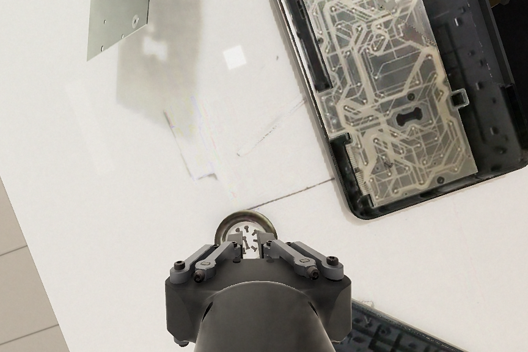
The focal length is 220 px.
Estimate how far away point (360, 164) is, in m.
0.238
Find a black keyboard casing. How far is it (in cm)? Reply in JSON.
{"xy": [494, 87], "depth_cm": 23.3}
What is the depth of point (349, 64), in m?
0.233
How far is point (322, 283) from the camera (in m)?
0.105
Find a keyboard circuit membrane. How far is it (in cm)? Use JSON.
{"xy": [416, 132], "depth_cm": 23.4}
